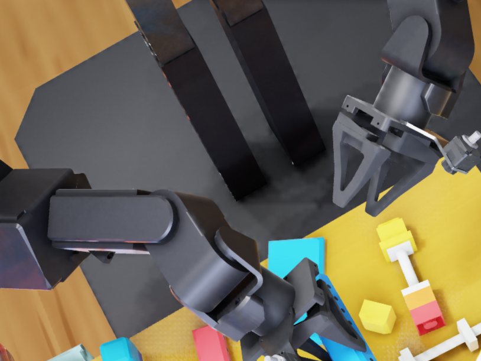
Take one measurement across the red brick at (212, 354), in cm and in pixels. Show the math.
Actual size ≈ 3.6 cm
Opposite edges: (198, 358), (229, 351)
Size in pixels = √((229 − 198)² + (358 − 351)²) = 32 px
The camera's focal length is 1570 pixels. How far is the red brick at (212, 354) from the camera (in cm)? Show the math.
Distance from the camera = focal length × actual size / size in pixels = 1570 × 3.6 / 32 = 176.6 cm
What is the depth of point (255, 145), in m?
2.197
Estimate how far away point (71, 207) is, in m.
1.486
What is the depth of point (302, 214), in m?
2.134
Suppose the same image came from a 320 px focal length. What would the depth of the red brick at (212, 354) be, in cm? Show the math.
Distance from the camera = focal length × actual size / size in pixels = 320 × 3.6 / 32 = 36.0 cm
